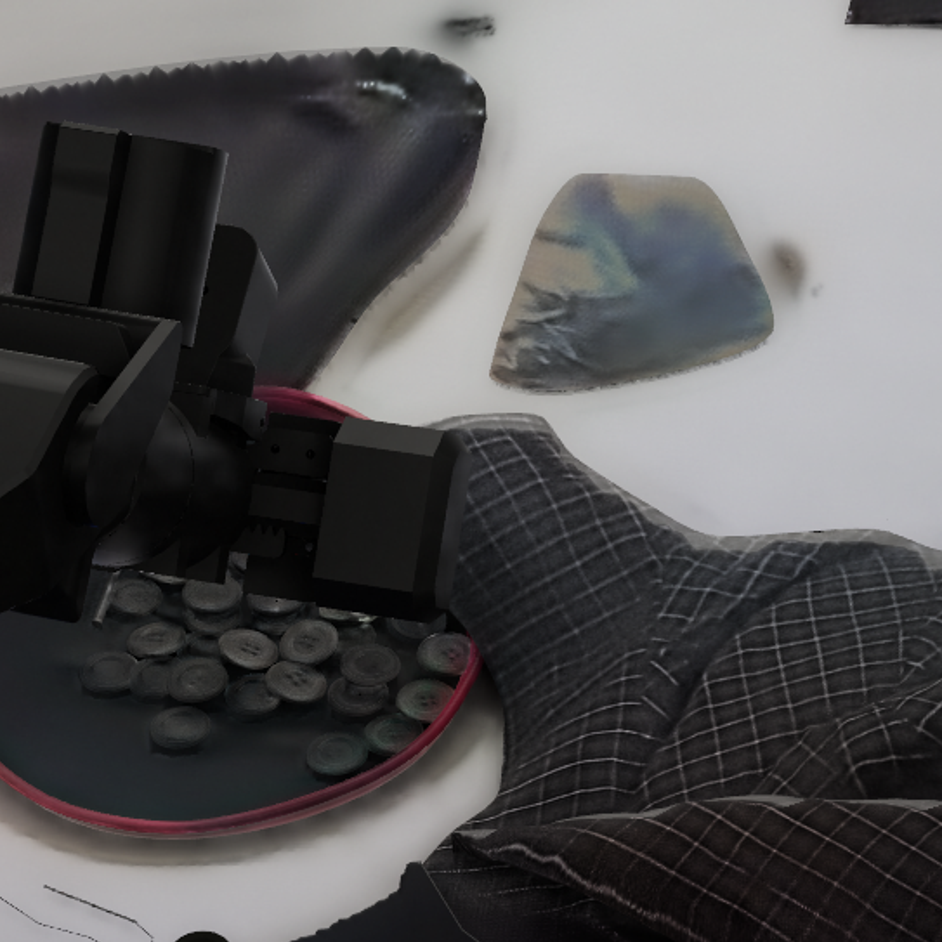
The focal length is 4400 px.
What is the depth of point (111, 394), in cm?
126.1
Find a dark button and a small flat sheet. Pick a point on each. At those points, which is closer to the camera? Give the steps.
Dark button: at (446, 647), depth ≈ 180.3 cm
Small flat sheet: at (635, 250), depth ≈ 198.3 cm
Depths: 180.3 < 198.3
Closer to the camera: dark button
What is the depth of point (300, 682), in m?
1.791
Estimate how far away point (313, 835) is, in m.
1.734
